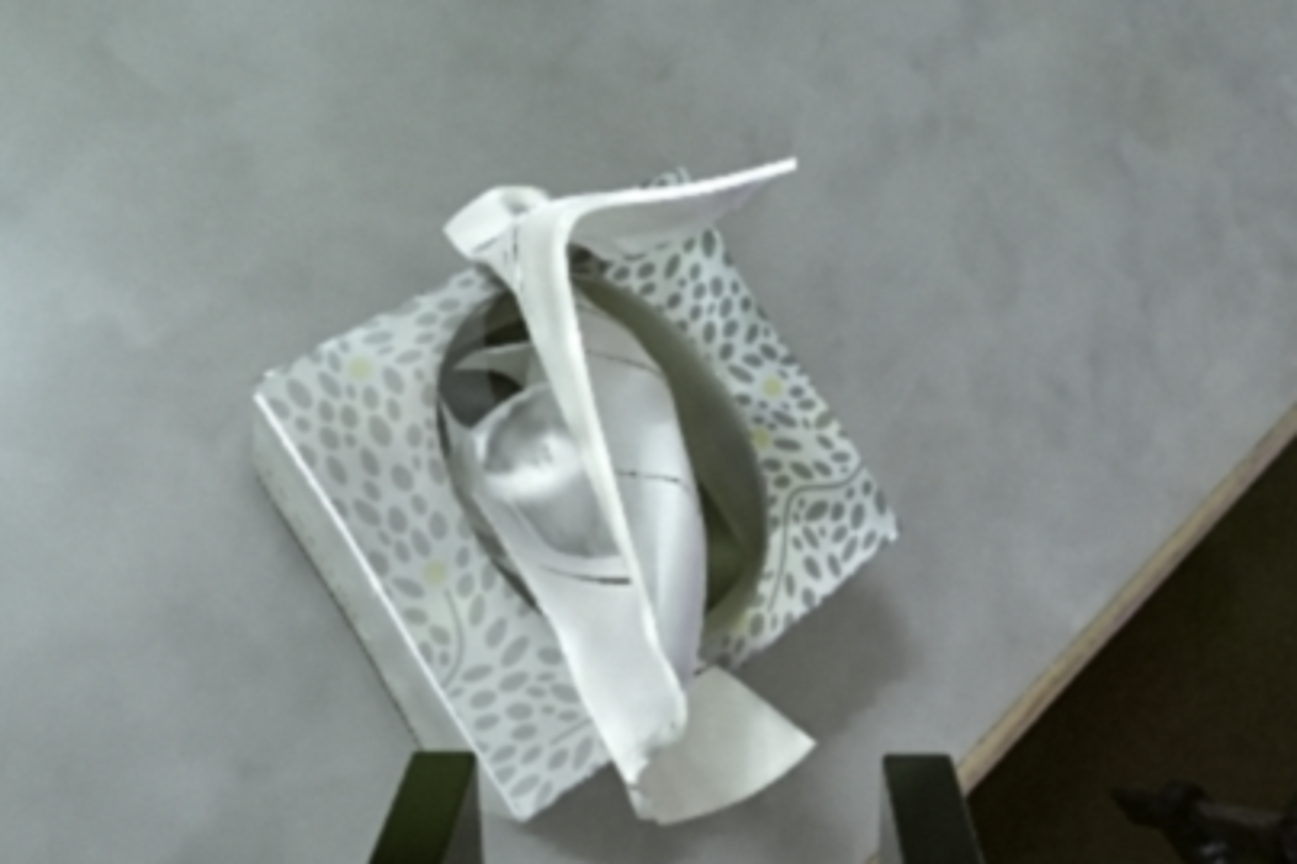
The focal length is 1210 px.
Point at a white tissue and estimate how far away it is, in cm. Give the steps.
Position in the image: (624, 643)
Opposite edges: (619, 193), (680, 822)
Size in the image = sqrt((680 - 619)^2 + (822 - 193)^2) = 632 px
Real size ≈ 10.9 cm
Distance from the camera = focal length * real size / size in the image = 1210 * 10.9 / 632 = 20.9 cm
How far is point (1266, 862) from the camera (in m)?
0.518
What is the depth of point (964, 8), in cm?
51.0
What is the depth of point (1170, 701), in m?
1.366
